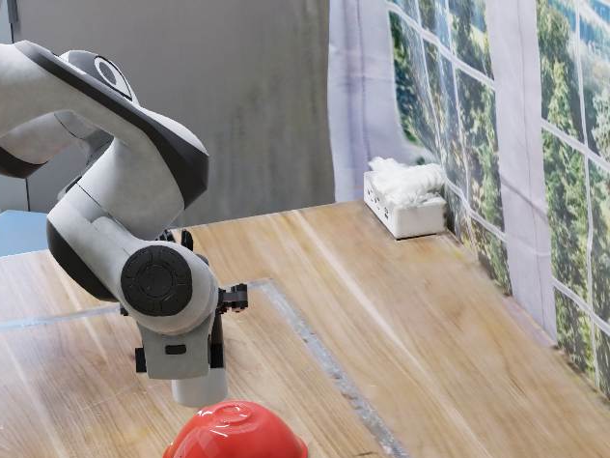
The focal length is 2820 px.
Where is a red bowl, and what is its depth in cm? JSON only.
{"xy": [207, 451], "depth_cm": 313.2}
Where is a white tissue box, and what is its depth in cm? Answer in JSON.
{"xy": [435, 208], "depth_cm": 371.7}
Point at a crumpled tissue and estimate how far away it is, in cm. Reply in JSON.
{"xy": [408, 187], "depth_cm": 372.3}
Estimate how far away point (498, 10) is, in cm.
336.4
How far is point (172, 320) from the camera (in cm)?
272.9
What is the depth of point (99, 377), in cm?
340.3
